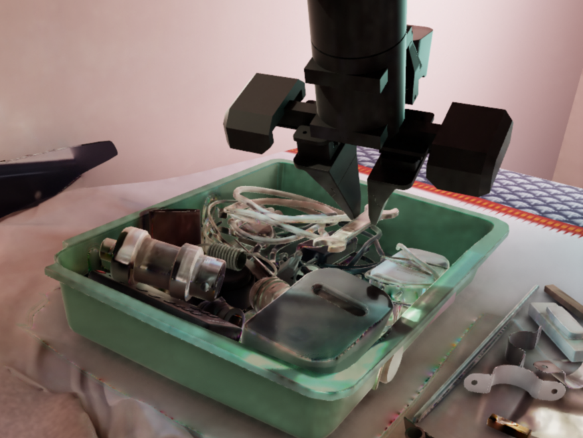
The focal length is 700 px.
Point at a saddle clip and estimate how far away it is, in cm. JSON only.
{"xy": [507, 377], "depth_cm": 57.1}
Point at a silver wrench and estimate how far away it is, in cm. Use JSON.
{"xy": [358, 224], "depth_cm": 52.6}
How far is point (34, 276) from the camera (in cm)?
64.3
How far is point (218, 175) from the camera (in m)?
0.963
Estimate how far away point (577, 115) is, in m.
2.129
